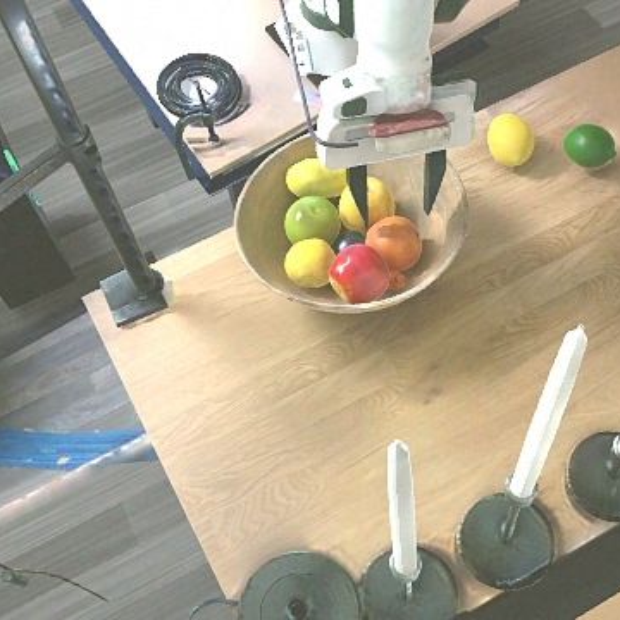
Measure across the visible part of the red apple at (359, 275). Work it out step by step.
Actual span ≈ 7.9 cm
Opposite edges: (337, 253), (380, 296)
Span in the image = sqrt((380 - 337)^2 + (296 - 253)^2) = 61 px
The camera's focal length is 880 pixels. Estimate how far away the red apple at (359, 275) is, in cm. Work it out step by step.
Depth = focal length * actual span / span in the image = 880 * 7.9 / 61 = 114.0 cm
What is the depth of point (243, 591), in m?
1.04
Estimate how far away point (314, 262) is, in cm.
116.7
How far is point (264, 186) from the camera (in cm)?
124.6
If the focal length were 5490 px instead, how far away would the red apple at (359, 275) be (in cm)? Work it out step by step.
Depth = focal length * actual span / span in the image = 5490 * 7.9 / 61 = 711.0 cm
